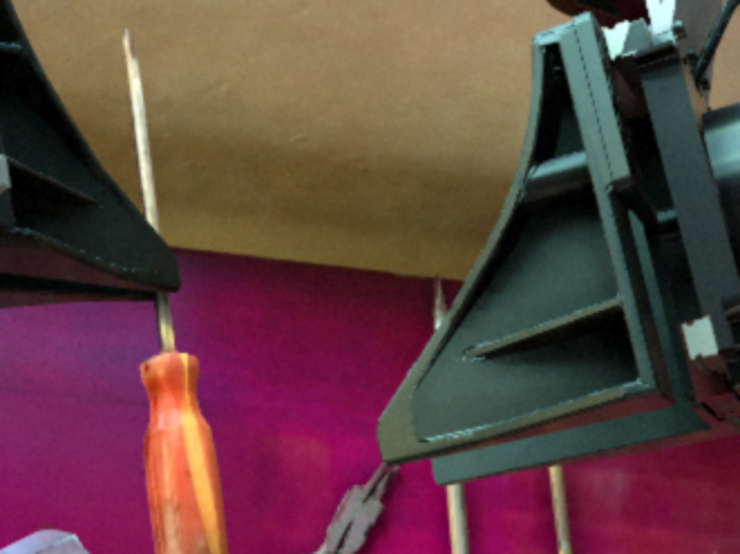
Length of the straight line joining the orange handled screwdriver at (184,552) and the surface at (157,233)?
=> About 9.7 centimeters
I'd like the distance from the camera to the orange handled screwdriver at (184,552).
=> About 40.2 centimeters
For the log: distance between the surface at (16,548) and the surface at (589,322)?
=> About 23.2 centimeters
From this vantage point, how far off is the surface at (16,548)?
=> About 49.9 centimeters
